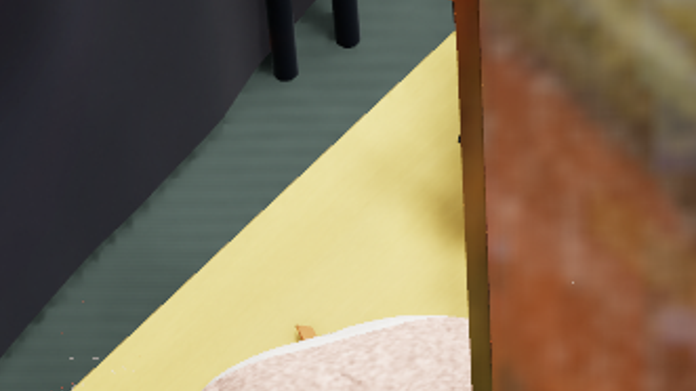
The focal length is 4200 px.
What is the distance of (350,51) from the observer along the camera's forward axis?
3.867 m

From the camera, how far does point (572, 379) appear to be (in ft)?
7.275

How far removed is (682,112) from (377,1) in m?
1.973

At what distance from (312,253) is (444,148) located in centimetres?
12.3

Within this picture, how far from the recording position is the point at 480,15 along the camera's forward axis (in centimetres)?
201.5

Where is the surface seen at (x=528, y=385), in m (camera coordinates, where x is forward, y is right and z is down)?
(2.264, 0.098, 0.103)

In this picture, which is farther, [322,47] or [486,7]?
[322,47]

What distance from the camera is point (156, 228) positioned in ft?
12.361

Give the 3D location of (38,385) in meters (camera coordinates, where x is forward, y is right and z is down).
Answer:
(3.681, -0.271, 0.167)

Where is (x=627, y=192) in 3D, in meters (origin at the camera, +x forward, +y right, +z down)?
(2.028, 0.135, -0.002)

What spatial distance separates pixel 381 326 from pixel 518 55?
2.175ft

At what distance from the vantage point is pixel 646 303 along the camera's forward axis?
2.094m

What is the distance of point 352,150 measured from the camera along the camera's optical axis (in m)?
2.887

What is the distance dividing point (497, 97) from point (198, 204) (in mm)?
1732

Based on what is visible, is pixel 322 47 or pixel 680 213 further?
pixel 322 47

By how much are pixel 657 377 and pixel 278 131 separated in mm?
1700

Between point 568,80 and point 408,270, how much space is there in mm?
844

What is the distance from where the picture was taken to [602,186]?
2.043 m

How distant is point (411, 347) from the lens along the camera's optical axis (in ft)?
8.647

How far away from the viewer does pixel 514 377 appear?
2271 mm
